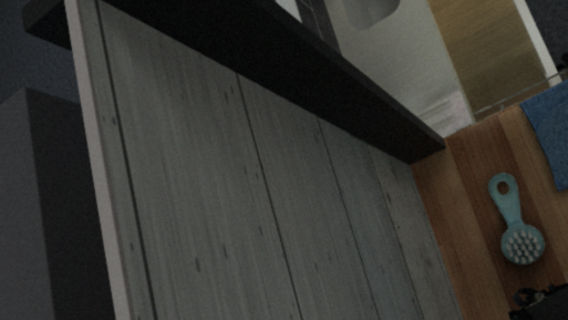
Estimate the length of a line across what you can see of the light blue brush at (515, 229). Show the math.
True size: about 9.7 cm
Opposite edges: (490, 179), (531, 262)
Size in pixels = sqrt((531 - 490)^2 + (262 - 179)^2) = 93 px
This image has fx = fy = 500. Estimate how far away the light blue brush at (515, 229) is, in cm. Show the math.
Depth = focal length * true size / size in pixels = 500 * 9.7 / 93 = 52.2 cm
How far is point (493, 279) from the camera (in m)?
0.53
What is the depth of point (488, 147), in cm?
54.4
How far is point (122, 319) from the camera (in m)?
0.18
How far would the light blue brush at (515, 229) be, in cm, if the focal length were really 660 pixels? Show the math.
Depth = focal length * true size / size in pixels = 660 * 9.7 / 93 = 68.8 cm
